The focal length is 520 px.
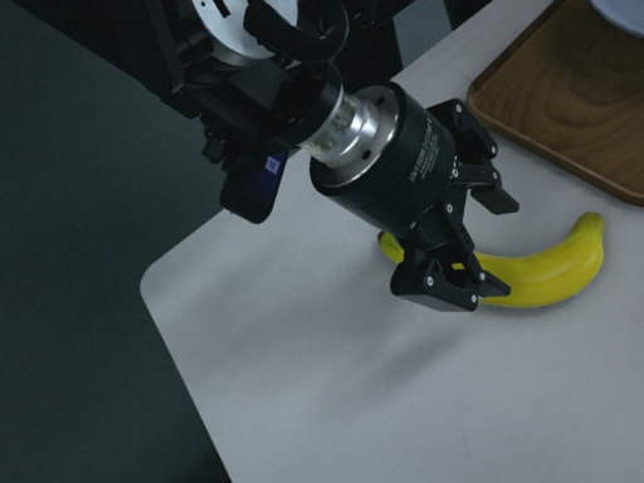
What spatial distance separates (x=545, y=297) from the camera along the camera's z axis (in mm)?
414

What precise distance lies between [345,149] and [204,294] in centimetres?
31.9

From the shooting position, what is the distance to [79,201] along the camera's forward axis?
178.9 centimetres

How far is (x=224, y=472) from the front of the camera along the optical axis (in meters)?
1.215

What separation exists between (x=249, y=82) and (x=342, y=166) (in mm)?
67

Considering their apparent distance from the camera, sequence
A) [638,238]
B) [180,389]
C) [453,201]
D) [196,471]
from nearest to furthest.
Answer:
1. [453,201]
2. [638,238]
3. [196,471]
4. [180,389]

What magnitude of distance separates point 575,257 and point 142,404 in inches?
48.57

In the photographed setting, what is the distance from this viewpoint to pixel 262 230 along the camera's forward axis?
0.561m

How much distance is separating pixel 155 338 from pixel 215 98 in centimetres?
128.9

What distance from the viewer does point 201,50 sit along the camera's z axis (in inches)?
8.02

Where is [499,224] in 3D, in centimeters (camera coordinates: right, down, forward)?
(16.5, -1.6, 48.0)

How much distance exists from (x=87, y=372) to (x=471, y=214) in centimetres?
131.7

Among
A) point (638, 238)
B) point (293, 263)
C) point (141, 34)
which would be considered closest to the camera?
point (141, 34)

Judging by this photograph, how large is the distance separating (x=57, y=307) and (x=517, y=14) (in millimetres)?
1526

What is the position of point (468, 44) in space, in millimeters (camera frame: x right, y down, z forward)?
(166, -223, 588)

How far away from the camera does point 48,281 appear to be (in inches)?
65.62

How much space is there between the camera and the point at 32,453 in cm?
139.9

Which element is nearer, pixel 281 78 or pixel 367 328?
pixel 281 78

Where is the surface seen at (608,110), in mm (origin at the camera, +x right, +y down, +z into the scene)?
(271, -125, 492)

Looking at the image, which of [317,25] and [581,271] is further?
[317,25]

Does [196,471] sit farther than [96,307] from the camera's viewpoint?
No

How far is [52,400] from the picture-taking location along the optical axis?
1.456 m

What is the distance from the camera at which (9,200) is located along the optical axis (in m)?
1.911
